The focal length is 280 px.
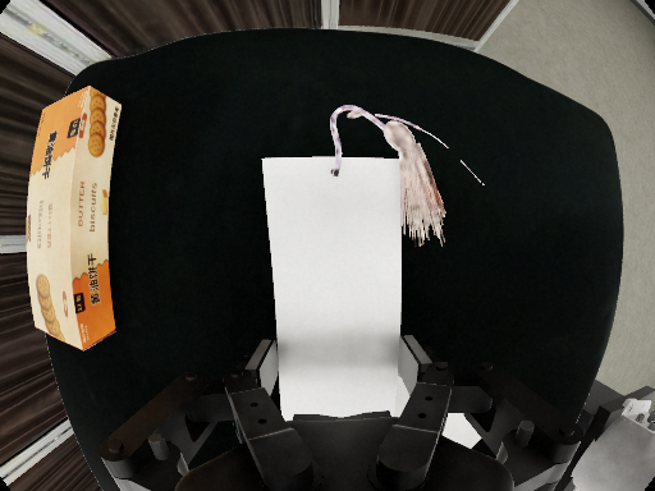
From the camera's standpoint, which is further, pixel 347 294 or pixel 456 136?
pixel 456 136

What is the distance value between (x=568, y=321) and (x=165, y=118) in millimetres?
434

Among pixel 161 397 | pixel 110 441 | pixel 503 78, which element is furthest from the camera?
pixel 503 78

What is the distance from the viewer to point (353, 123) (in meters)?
0.196

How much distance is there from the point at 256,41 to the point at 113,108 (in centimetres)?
15.0

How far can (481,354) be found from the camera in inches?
7.94

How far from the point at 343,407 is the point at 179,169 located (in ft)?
0.696

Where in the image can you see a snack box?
[83,132]

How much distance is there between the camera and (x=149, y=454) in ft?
0.169

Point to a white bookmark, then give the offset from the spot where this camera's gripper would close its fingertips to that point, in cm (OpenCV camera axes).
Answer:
(321, 255), offset (-0.9, -5.5, -0.4)

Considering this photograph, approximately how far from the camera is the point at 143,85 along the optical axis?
196 mm

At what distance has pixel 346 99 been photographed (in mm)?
195

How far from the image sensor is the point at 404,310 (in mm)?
201

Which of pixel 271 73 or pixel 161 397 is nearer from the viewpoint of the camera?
pixel 161 397

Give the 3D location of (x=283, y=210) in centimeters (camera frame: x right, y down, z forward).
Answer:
(-2.2, -1.8, 13.8)

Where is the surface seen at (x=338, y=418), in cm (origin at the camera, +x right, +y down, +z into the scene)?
(0.3, 5.4, 7.5)

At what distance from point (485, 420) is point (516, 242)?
0.550 ft

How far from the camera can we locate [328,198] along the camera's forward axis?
0.137 m

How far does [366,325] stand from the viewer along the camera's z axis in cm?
14.1
